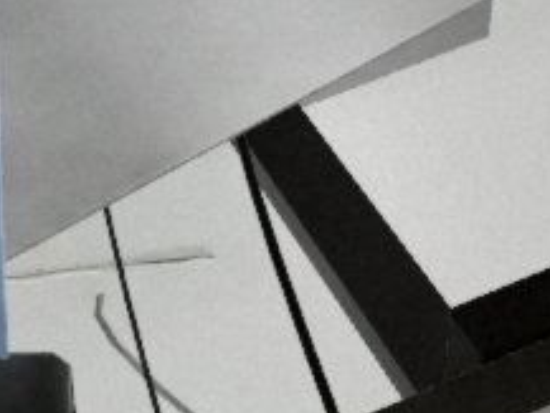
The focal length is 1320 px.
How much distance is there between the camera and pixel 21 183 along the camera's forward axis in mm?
243

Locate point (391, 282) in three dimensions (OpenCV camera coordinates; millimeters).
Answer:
(105, 70, 1237)

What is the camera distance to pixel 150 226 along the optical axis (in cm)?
160.4

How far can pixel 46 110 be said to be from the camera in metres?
0.234

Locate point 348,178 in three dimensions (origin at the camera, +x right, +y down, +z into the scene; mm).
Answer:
(71, -27, 1327)

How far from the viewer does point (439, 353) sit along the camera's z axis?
3.878 feet

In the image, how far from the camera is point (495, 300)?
1.233 ft

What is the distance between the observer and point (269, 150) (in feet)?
4.454

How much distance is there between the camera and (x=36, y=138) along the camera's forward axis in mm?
237

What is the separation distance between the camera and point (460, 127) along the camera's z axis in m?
1.745

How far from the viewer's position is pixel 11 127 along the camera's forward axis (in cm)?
23.2

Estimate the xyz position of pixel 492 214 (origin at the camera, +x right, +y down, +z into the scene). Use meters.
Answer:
(0.300, 0.012, 1.912)
